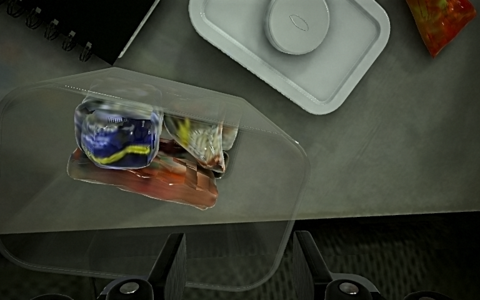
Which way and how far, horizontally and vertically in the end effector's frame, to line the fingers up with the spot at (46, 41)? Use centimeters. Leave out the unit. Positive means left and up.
(+16.5, +10.7)
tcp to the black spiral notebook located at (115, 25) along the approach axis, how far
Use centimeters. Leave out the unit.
14.7
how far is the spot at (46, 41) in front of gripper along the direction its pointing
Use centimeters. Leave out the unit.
16.2
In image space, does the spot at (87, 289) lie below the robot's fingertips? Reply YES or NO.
YES.
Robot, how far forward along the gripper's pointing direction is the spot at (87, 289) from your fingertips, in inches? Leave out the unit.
11.1
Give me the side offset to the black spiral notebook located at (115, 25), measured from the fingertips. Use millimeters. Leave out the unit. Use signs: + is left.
+99
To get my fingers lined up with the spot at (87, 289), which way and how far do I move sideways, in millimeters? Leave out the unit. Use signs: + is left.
+213
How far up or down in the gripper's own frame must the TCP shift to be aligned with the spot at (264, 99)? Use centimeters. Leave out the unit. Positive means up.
+5.7
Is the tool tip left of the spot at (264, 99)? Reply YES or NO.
YES.
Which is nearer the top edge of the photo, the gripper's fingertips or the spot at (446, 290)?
The gripper's fingertips.
